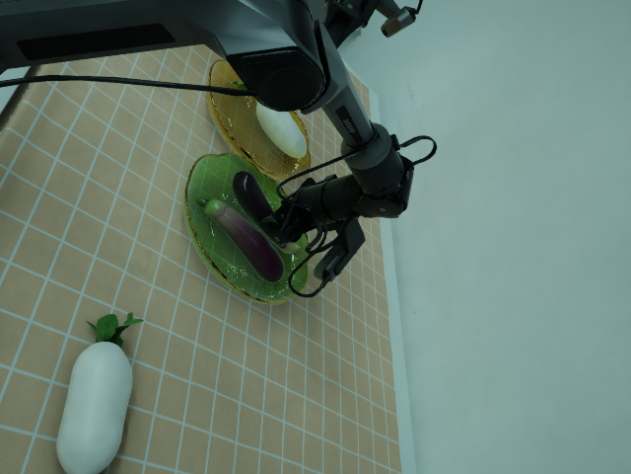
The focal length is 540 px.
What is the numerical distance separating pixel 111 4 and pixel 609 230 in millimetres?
833

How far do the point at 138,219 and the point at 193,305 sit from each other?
0.131 metres

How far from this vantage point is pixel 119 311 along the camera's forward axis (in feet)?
2.007

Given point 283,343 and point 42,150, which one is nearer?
point 42,150

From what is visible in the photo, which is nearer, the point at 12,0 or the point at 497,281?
the point at 12,0

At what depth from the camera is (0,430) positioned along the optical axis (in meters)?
0.469

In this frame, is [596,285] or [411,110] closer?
[596,285]

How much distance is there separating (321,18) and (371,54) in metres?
0.557

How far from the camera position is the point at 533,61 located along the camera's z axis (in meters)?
1.233

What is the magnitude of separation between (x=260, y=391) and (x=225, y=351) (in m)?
0.075

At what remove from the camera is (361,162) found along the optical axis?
22.95 inches

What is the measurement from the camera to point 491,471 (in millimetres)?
840

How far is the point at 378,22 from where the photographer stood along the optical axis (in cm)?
185.9

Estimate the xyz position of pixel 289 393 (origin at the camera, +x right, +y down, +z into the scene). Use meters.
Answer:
(-0.037, 0.221, 0.766)

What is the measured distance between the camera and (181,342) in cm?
66.0

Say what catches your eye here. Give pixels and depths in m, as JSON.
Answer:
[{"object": "purple eggplant", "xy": [235, 225], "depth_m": 0.779}, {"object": "white radish", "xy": [89, 382], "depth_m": 0.501}]

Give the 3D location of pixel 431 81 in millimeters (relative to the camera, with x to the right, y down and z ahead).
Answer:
(315, -422, 1469)

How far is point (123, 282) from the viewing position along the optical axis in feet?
2.075
